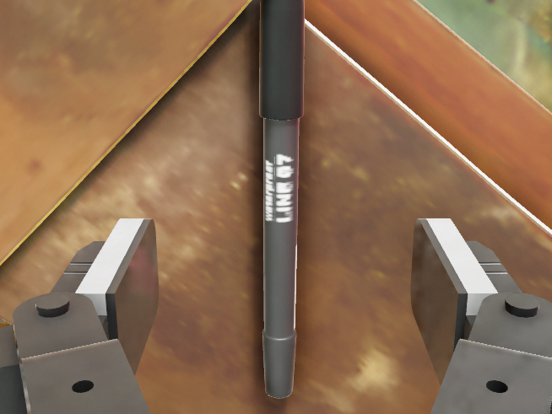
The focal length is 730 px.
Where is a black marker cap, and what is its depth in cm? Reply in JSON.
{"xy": [275, 51], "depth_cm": 20.5}
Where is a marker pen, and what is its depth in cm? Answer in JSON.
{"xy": [274, 254], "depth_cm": 22.5}
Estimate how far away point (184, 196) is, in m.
0.232
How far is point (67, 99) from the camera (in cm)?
21.0
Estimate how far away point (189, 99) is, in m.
0.223
